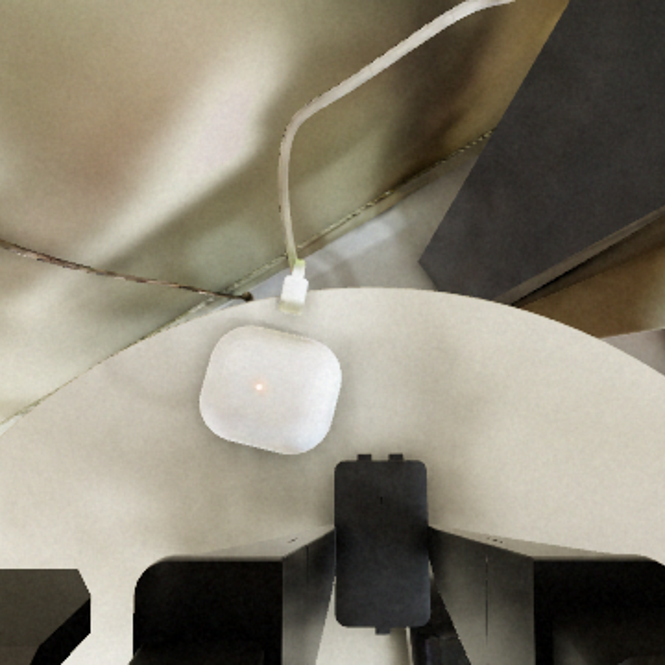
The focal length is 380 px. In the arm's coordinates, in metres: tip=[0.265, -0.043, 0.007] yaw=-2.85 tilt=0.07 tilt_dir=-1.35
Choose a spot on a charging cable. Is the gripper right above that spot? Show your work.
Charging cable: pixel (296, 289)
Going straight down, the gripper lands at: (380, 518)
Error right in the picture ≈ -0.036 m
Error up in the picture ≈ 0.097 m
Picture right, in the arm's axes = (cos(yaw), sin(yaw)) = (cos(-2.85), sin(-2.85)) = (-0.958, -0.287)
Picture up, in the arm's axes = (-sin(yaw), cos(yaw)) = (0.287, -0.958)
Move = error right * picture right + error up * picture up = -0.036 * (-0.958, -0.287) + 0.097 * (0.287, -0.958) = (0.062, -0.083) m
New position = tip + move = (0.265, -0.043) + (0.062, -0.083) = (0.327, -0.126) m
Length of the move = sqrt(0.062^2 + (-0.083)^2) = 0.104 m
Lined up (within 0.02 m)? 0.104 >= 0.02, so no
